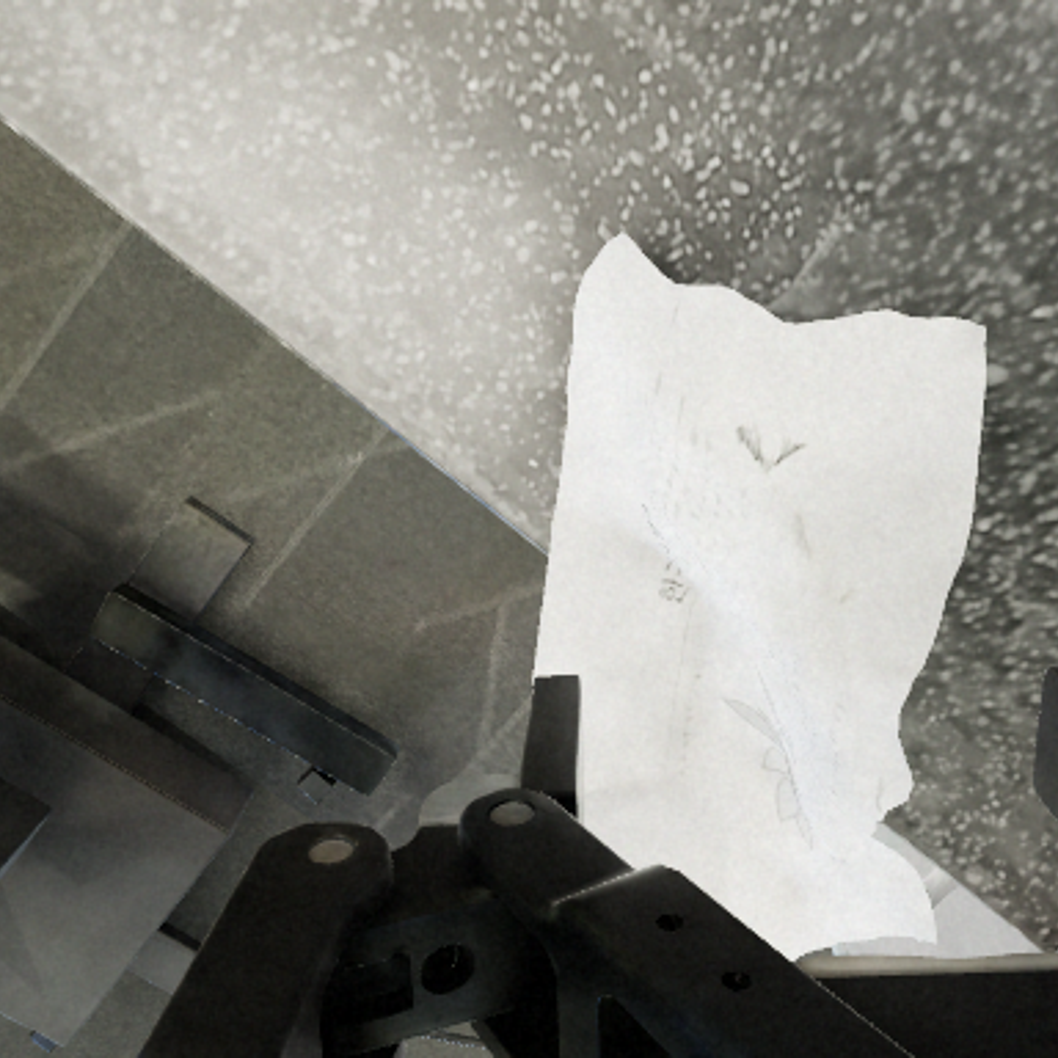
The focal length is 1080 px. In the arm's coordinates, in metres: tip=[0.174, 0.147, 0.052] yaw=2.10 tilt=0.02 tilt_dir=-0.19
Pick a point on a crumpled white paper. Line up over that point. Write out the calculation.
Crumpled white paper: pixel (725, 703)
Going straight down, the gripper lands at: (793, 687)
Error right in the picture ≈ -0.003 m
Error up in the picture ≈ -0.037 m
Picture right, in the arm's axes = (cos(yaw), sin(yaw)) = (cos(2.10), sin(2.10)) = (-0.505, 0.863)
Picture up, in the arm's axes = (-sin(yaw), cos(yaw)) = (-0.863, -0.505)
Move = error right × picture right + error up × picture up = -0.003 × (-0.505, 0.863) + (-0.037) × (-0.863, -0.505) = (0.033, 0.016) m
Target = tip + move = (0.174, 0.147) + (0.033, 0.016) = (0.207, 0.163) m
Distance to move = √(0.033² + 0.016²) = 0.037 m
Already lined up (within 0.02 m)? 0.037 ≥ 0.02, so no
